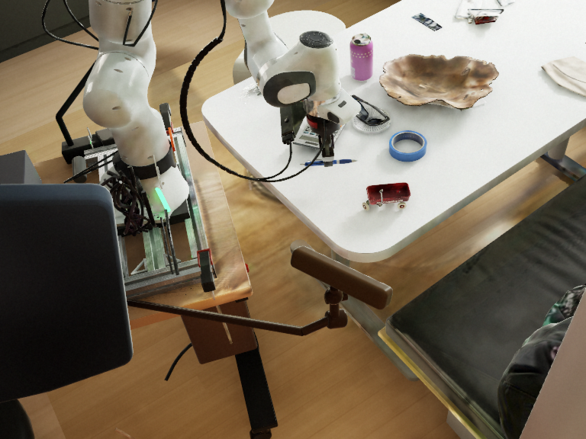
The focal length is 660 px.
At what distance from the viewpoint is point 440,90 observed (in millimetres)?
1814

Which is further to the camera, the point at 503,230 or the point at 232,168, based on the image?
the point at 232,168

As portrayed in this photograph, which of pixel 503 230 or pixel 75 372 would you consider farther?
pixel 503 230

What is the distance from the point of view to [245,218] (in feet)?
8.468

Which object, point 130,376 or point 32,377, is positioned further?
point 130,376

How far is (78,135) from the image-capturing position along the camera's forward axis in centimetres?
302.1

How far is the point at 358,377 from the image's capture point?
208.2cm

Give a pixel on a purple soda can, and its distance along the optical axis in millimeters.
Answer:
(361, 43), 1816 millimeters

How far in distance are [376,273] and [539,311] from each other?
82.0 cm

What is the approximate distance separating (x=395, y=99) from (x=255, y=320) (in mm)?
898

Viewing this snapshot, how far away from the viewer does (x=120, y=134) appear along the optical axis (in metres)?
1.341

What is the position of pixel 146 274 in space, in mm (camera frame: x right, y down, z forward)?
(-314, 119, 1417)

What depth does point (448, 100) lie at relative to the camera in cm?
176.7

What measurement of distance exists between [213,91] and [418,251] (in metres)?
1.346

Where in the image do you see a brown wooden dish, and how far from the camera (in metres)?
(461, 88), 1.793 metres

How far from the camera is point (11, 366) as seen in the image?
3.784 feet

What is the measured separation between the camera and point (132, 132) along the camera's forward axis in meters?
1.334

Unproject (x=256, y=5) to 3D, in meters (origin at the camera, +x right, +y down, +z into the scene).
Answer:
(-0.065, -0.386, 1.189)

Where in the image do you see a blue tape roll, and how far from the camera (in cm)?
(423, 142), 166.2 cm

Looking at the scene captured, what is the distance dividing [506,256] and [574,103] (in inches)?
17.83
